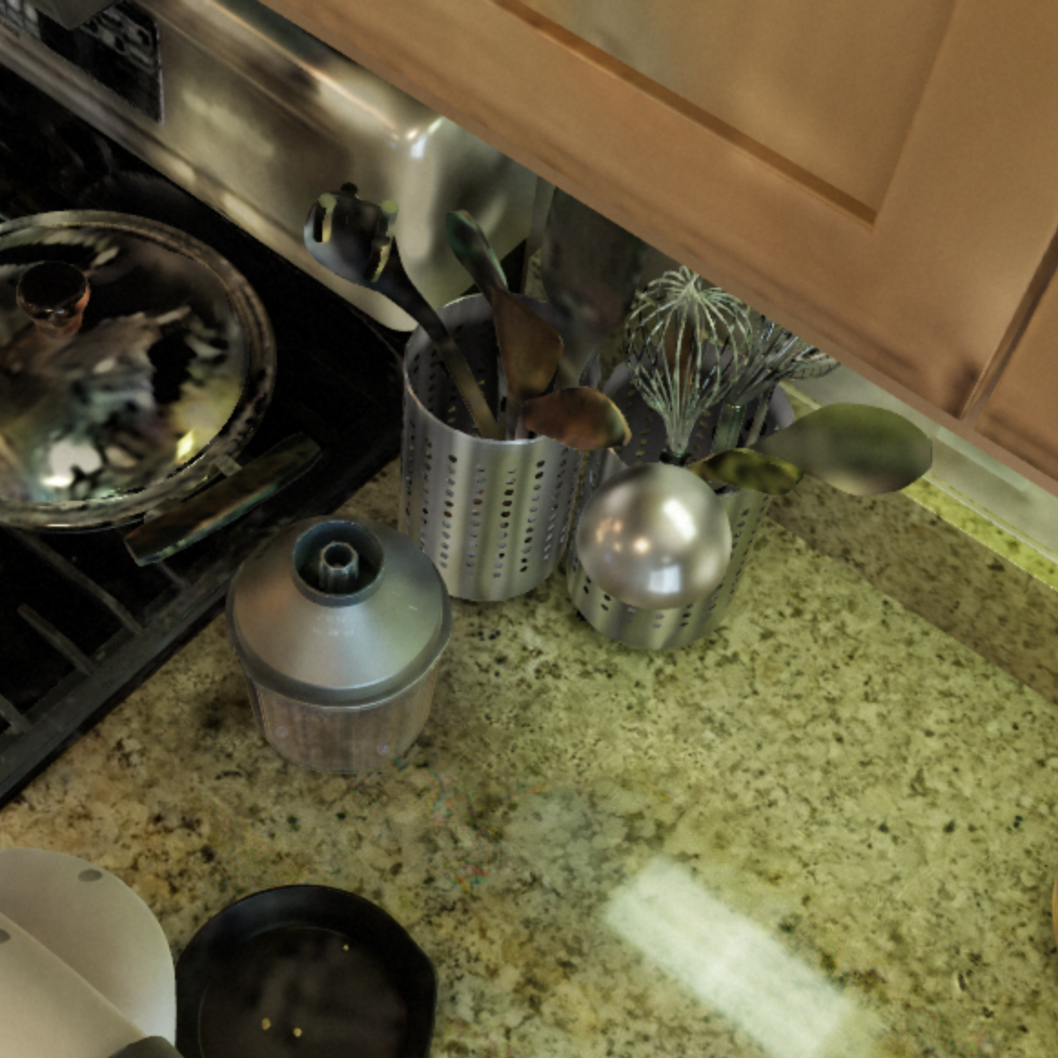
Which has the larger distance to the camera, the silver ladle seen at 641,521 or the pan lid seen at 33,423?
The pan lid, by depth.
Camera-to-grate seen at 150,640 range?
108.8 cm from the camera.
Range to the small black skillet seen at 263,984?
About 98.7 cm from the camera.
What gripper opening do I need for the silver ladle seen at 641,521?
I'd estimate 8.6 cm.
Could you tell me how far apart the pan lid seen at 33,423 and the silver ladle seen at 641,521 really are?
Close to 41.1 cm.
